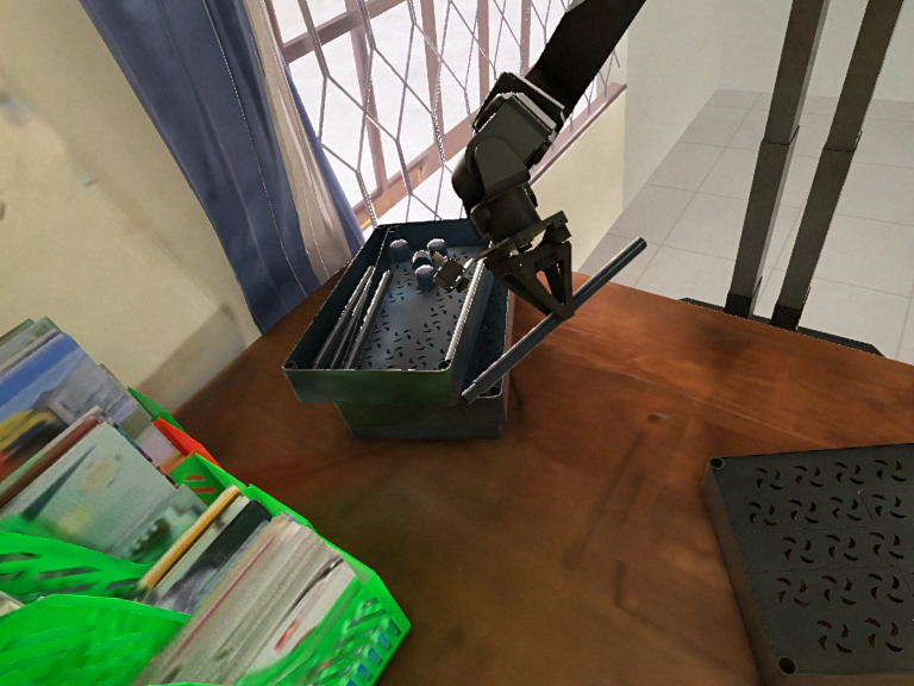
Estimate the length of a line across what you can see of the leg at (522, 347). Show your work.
Actual span ≈ 13.5 cm
Opposite edges: (464, 400), (558, 316)
Apparent span = √((558 − 464)² + (400 − 316)²) = 126 px
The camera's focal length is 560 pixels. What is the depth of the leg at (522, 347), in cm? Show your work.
Distance from the camera = focal length × actual span / apparent span = 560 × 13.5 / 126 = 60.0 cm
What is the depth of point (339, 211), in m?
1.12
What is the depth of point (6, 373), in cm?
51.8
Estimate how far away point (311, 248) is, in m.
1.06
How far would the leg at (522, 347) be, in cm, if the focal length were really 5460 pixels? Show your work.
Distance from the camera = focal length × actual span / apparent span = 5460 × 13.5 / 126 = 585.0 cm
